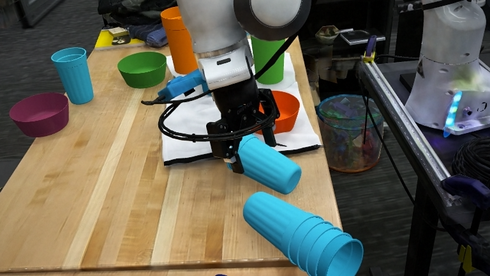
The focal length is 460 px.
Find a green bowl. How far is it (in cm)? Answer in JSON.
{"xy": [150, 71], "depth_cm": 109.1}
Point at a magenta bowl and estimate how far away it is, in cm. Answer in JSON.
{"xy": [34, 108], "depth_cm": 103.3}
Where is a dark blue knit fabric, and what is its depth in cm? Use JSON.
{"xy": [155, 36], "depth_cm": 129.7}
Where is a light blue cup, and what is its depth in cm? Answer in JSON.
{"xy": [314, 235], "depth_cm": 60.5}
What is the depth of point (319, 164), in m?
0.840
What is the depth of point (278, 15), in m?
0.582
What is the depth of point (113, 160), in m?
0.890
